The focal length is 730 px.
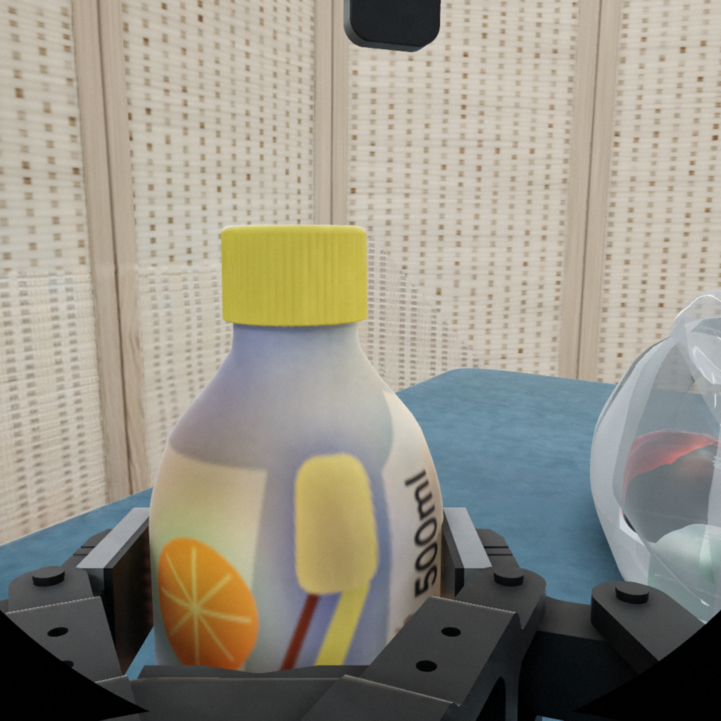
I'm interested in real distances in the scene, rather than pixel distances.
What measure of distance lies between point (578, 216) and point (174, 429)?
4.544ft

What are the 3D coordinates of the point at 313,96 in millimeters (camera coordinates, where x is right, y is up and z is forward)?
(-84, 475, 1313)

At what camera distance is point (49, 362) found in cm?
90.4

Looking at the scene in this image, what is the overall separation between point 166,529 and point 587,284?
4.615ft

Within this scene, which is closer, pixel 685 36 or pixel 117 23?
pixel 117 23

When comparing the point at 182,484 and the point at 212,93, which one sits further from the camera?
the point at 212,93

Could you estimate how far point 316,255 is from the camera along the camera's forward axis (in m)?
0.135

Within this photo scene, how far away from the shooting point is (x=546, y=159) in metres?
1.401

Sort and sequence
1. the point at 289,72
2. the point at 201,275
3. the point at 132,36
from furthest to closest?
the point at 289,72
the point at 201,275
the point at 132,36

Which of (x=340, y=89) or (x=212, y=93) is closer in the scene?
(x=212, y=93)

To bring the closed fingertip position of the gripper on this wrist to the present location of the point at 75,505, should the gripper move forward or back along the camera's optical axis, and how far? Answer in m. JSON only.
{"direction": "forward", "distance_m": 0.793}

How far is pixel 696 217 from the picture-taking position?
1.391 metres

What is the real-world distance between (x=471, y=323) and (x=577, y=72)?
50.9 cm

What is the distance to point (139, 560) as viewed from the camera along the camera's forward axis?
143 millimetres

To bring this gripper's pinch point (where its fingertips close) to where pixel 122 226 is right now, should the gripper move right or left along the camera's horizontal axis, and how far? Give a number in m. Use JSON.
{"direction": "left", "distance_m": 0.300}

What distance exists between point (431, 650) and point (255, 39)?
4.009ft

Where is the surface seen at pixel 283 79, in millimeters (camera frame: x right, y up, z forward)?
(-130, 474, 1236)

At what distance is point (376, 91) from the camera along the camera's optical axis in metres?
1.337

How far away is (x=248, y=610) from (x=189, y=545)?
1.6cm

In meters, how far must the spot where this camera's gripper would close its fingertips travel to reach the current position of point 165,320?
0.944

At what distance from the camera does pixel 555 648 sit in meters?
0.113

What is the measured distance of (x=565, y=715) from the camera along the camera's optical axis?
0.113 m

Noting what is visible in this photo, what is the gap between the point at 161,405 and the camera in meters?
1.067

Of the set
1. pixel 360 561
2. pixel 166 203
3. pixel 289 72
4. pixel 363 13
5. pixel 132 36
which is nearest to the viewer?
pixel 360 561

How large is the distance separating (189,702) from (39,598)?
0.039 meters

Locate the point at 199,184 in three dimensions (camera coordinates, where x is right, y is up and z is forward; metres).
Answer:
(-0.241, 0.264, 1.095)

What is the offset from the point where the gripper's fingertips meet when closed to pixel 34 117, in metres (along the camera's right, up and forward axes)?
(-0.370, 0.329, 0.697)
